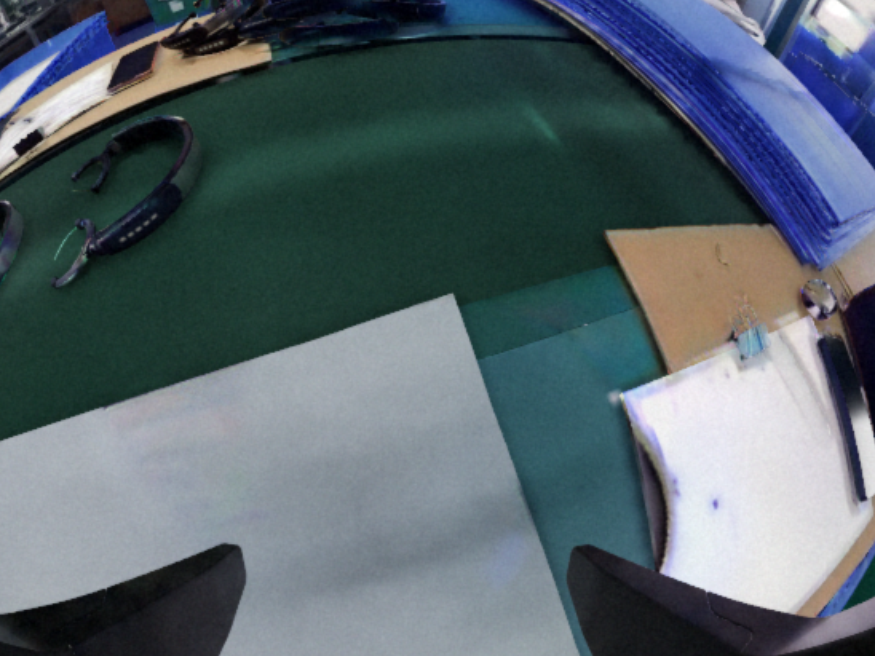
**Question:** The black headband located at [125, 230] on the left side of the tool?
**Answer:** Yes

**Question:** Quick one: is the white notepad located at [712, 513] leftward of the tool tip?
**Answer:** No

**Question:** Checking alignment with the surface at [733, 233]: does the arm go left or right? Tell me briefly.
**Answer:** Easy: right.

**Question:** Is the surface at [671, 466] positioned to the left or right of the gripper in this frame? Tell me briefly.
**Answer:** It's right for the surface at [671, 466].

**Question:** do i go right to grab the surface at [679, 468]?
**Answer:** Yes

